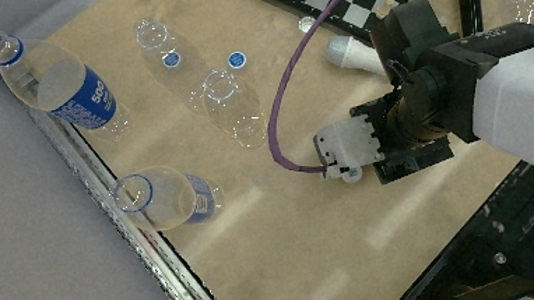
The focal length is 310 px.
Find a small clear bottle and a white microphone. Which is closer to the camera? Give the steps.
Small clear bottle: pixel (167, 66), depth ≈ 33.3 cm
White microphone: pixel (341, 52), depth ≈ 47.0 cm
Comparison: 33.3 < 47.0
Closer to the camera: small clear bottle
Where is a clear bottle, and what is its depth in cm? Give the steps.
Location: (53, 87)
Endpoints: (42, 110), (71, 50)
Apparent size = √((71 - 42)² + (110 - 50)²) = 67 px
Actual size ≈ 7.3 cm
Distance from the camera = focal length · actual size / apparent size = 310 · 7.3 / 67 = 33.8 cm
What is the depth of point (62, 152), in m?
0.543
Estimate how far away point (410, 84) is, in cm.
22.6
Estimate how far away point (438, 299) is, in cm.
38.9
